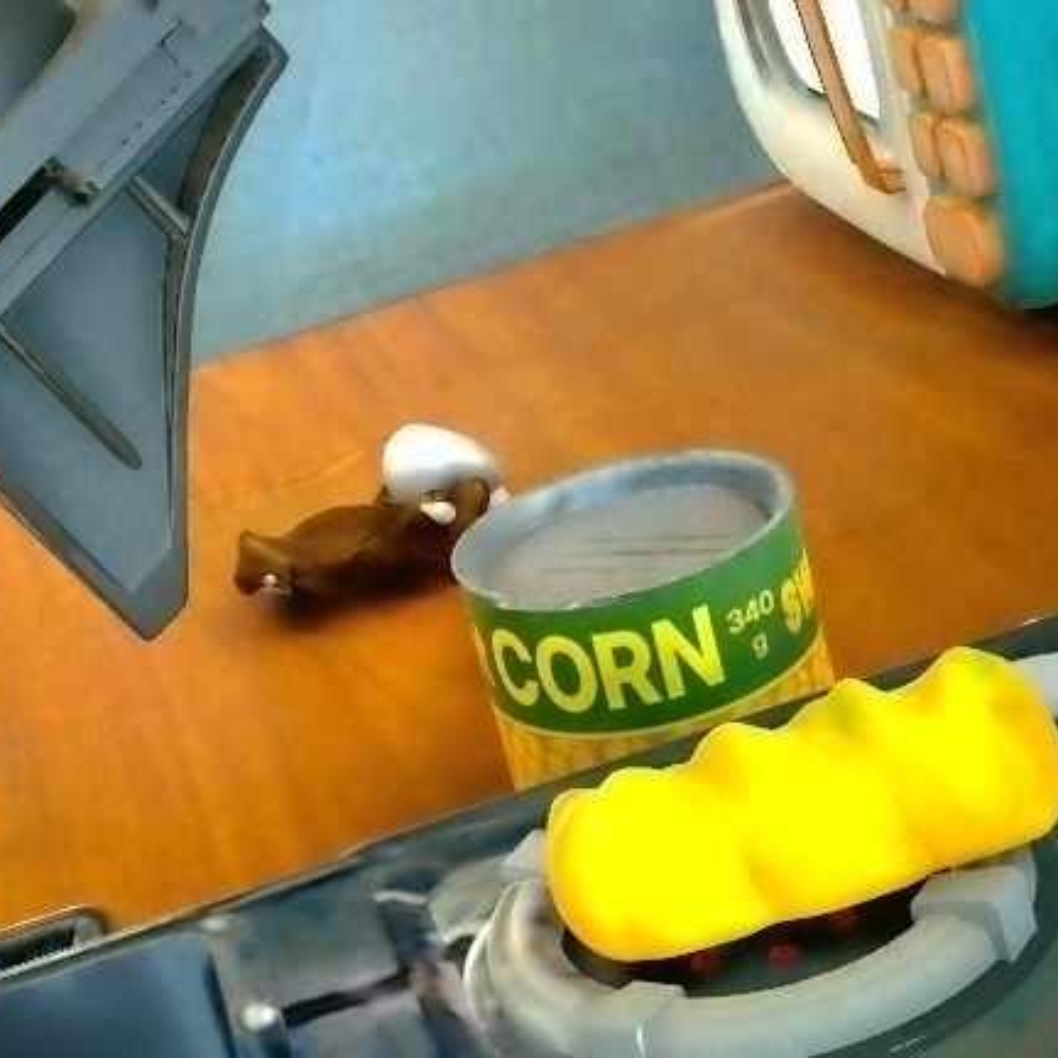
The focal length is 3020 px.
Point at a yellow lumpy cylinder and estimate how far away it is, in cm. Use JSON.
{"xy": [951, 782], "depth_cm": 44.2}
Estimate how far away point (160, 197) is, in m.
0.589
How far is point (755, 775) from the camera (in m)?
0.447
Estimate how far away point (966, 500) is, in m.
0.686
